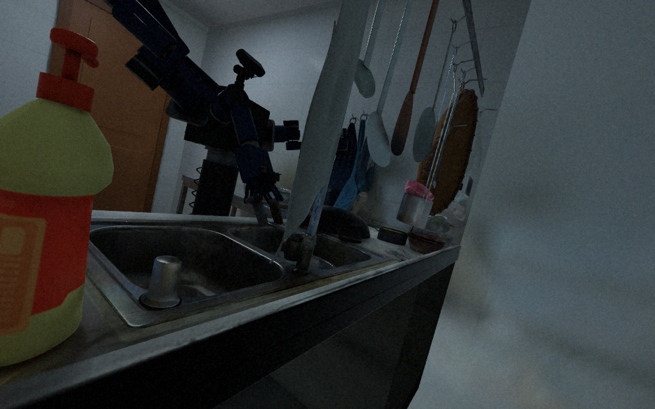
Give the depth of the metal utensil holder at column 414, row 217 relative to the camera.
Answer: 784 mm
Of the two, the metallic soap pump at column 161, row 285 and the sink tap at column 299, row 255, which one is farther back?
Answer: the sink tap
What's farther from the viewpoint: the metal ladle at column 361, row 78 or the long hanging strip at column 319, row 138?
Answer: the metal ladle
Distance, the sink tap at column 299, row 255 to the metallic soap pump at column 161, row 285?
Answer: 277 mm
